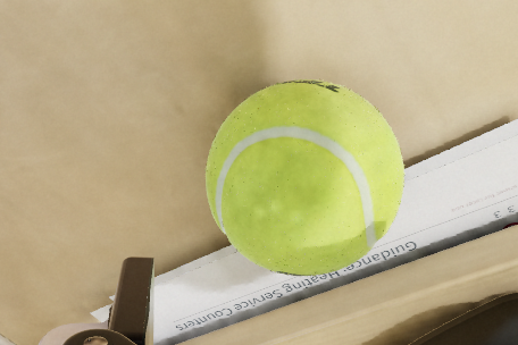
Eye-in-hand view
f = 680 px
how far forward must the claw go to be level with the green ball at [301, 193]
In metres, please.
It's 0.038 metres.
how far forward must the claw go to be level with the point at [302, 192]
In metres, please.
It's 0.038 metres.
